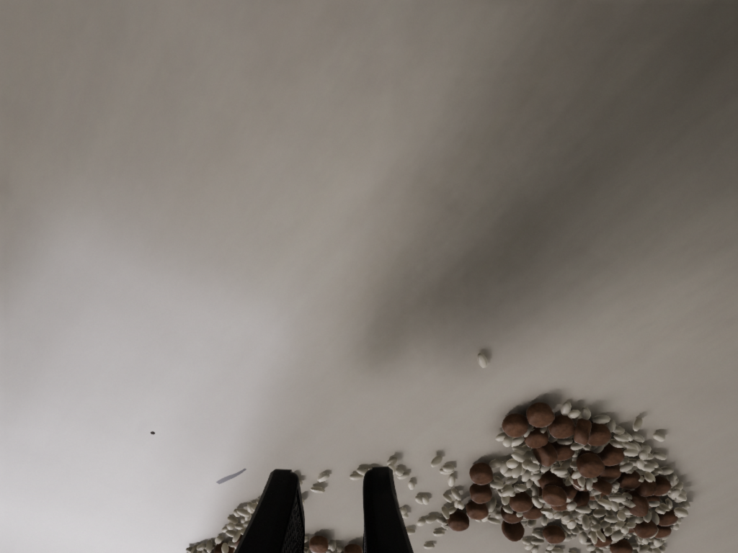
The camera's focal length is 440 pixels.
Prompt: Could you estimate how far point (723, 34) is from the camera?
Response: roughly 8.1 cm

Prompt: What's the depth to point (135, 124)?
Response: roughly 9.0 cm

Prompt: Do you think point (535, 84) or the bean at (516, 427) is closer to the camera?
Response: point (535, 84)

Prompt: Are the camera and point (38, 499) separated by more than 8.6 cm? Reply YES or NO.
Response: YES

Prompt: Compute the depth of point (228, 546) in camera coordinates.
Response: roughly 17.0 cm

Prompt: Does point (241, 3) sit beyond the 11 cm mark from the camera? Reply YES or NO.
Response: NO

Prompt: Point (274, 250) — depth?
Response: roughly 10.5 cm

